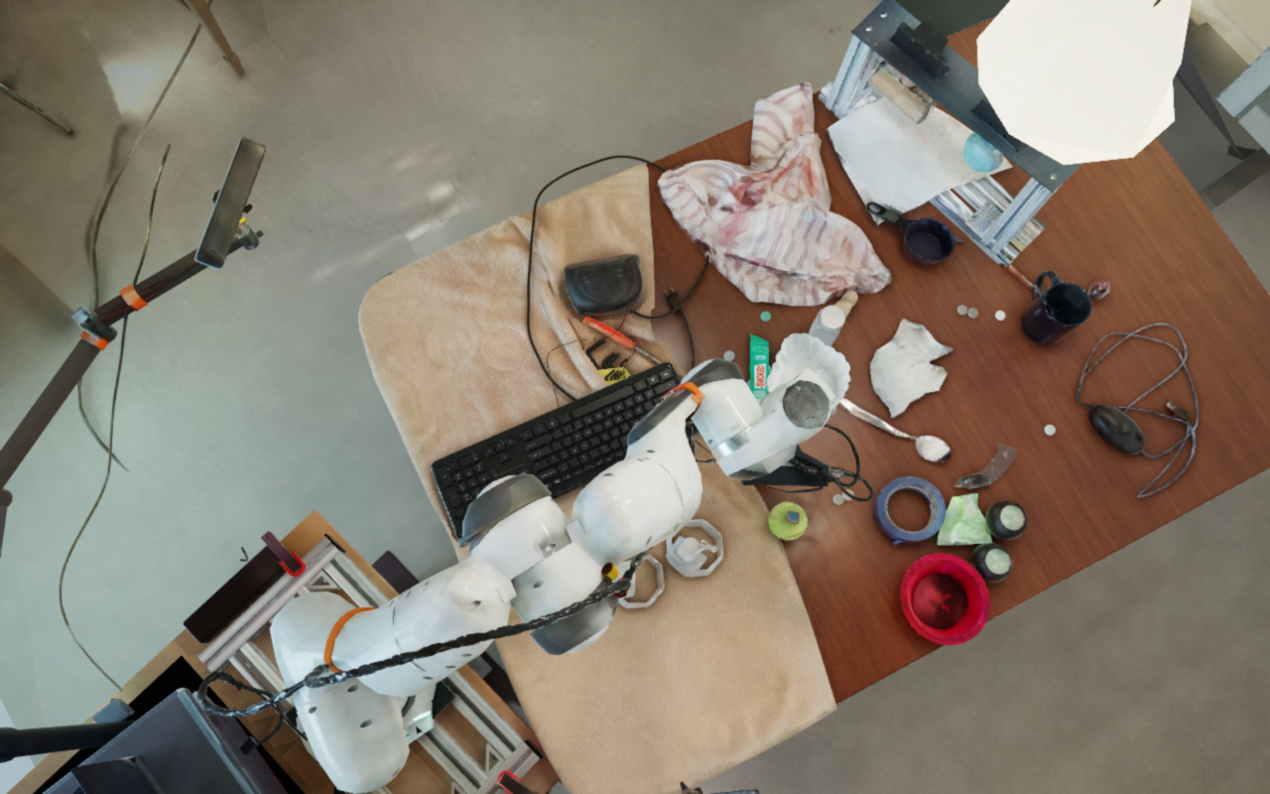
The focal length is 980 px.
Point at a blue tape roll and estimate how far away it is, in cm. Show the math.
Location: (934, 497)
Edges: (879, 525), (940, 494)
Apparent size = sqrt((940 - 879)^2 + (525 - 494)^2) = 68 px
Physical size: about 11.6 cm
Distance from the camera = focal length * physical size / apparent size = 980 * 11.6 / 68 = 167.2 cm
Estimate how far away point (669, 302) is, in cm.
177.4
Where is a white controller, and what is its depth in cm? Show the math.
Location: (689, 555)
Edges: (675, 569), (715, 529)
Apparent size = sqrt((715 - 675)^2 + (569 - 529)^2) = 57 px
Physical size: about 9.4 cm
Distance from the camera = focal length * physical size / apparent size = 980 * 9.4 / 57 = 161.6 cm
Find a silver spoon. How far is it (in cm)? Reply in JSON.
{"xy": [935, 453], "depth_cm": 169.7}
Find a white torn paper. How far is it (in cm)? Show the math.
Location: (911, 365)
Edges: (879, 348), (933, 392)
Apparent size = sqrt((933 - 879)^2 + (392 - 348)^2) = 70 px
Physical size: about 12.1 cm
Distance from the camera = focal length * physical size / apparent size = 980 * 12.1 / 70 = 169.4 cm
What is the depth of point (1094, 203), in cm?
185.8
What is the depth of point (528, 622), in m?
1.010
